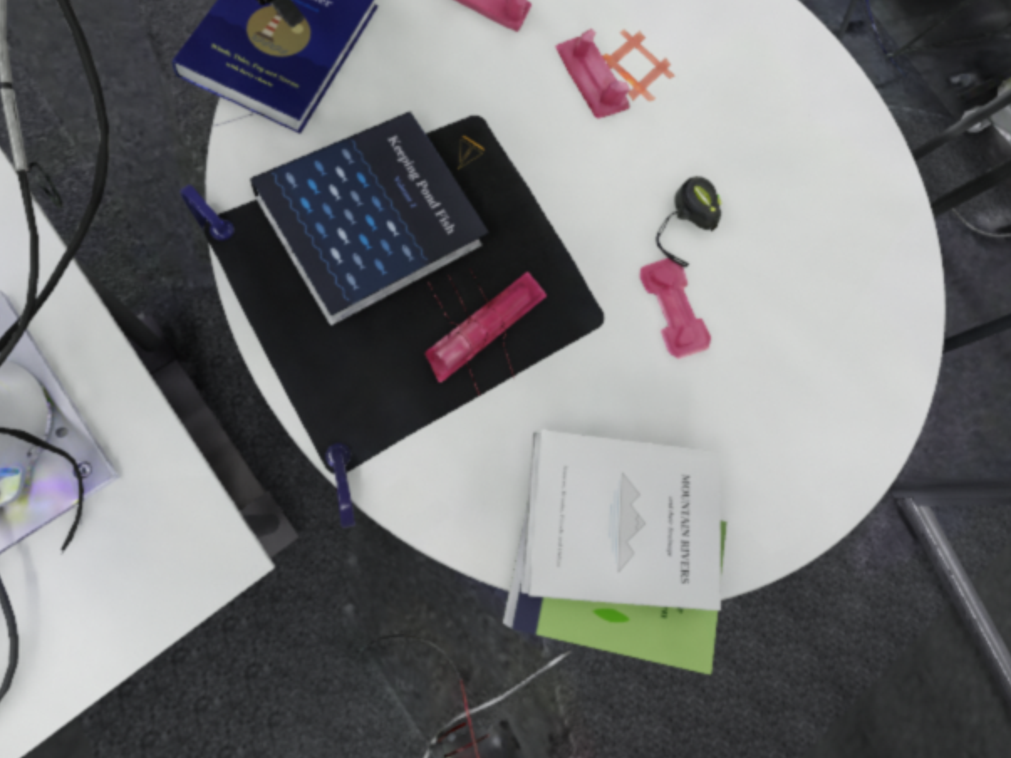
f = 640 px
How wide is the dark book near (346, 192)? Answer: Maybe 24.0 cm.
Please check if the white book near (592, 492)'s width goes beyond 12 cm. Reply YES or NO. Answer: YES
